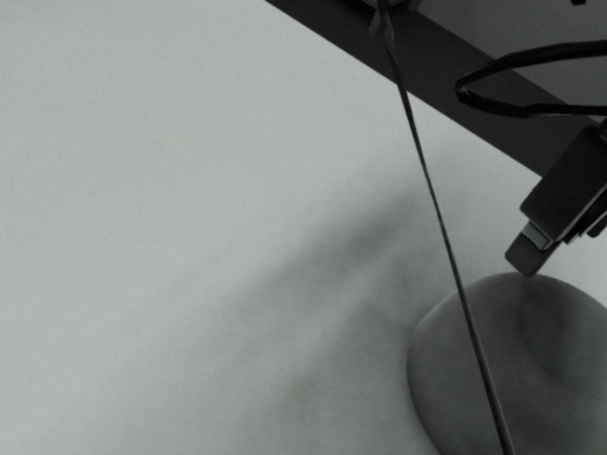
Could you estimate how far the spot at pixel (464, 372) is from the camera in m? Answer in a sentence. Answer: Measured from the camera, the spot at pixel (464, 372) is 0.360 metres away.
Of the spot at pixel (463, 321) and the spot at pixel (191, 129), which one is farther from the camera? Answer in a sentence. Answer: From the camera's viewpoint, the farther of the spot at pixel (191, 129) and the spot at pixel (463, 321) is the spot at pixel (191, 129).
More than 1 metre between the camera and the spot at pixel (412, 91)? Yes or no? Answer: Yes
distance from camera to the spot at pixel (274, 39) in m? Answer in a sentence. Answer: The scene depth at the spot at pixel (274, 39) is 0.660 metres.
